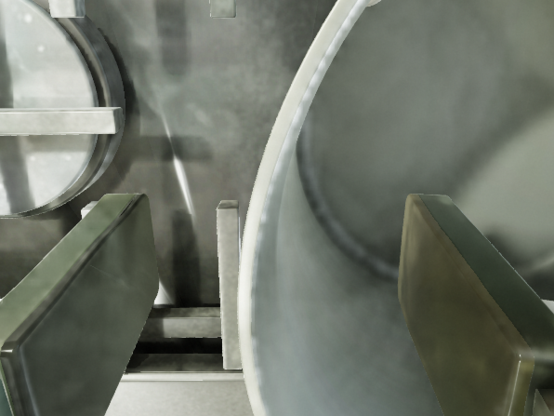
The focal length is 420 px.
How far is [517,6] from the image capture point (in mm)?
145

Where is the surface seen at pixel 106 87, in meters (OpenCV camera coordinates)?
(-0.080, -0.058, 0.196)

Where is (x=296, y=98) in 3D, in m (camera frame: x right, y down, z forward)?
(0.003, -0.014, 0.052)

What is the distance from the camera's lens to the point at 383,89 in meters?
0.158

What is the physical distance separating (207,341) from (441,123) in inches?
7.65

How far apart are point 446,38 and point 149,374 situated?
205 mm

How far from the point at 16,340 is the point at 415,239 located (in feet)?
0.174

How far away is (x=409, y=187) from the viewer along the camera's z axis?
0.176 meters

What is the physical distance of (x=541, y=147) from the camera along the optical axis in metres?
0.168

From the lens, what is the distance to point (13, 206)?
21.4cm

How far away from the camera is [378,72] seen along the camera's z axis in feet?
0.510

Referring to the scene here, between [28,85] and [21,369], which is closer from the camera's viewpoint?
[21,369]

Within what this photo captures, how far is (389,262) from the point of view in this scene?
0.625 ft

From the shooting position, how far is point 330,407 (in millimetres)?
104

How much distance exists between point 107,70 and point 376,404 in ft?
0.578

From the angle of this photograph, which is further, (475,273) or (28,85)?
(28,85)

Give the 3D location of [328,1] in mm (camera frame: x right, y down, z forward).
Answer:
(25, -100, 193)

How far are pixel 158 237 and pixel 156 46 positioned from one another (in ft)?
0.348

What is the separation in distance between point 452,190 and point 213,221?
0.422 feet

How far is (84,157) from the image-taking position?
0.203 meters

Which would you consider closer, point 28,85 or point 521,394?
point 521,394
